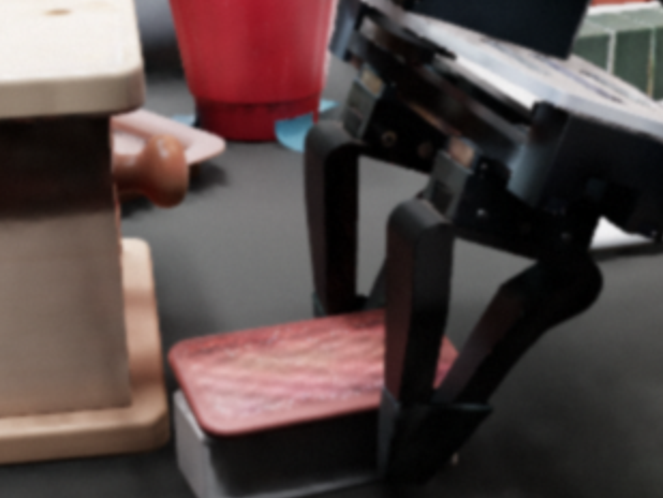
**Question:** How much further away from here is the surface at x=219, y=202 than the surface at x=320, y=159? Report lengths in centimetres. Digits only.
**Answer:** 21.3

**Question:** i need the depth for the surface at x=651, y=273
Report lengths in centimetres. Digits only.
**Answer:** 56.8

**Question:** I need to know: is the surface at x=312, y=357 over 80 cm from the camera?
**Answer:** no

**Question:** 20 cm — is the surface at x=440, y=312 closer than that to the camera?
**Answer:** no

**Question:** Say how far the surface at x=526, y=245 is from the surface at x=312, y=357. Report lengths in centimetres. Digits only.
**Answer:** 7.6

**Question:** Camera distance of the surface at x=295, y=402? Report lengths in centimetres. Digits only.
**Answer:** 41.2

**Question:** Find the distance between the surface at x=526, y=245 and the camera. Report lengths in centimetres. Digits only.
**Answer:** 38.3

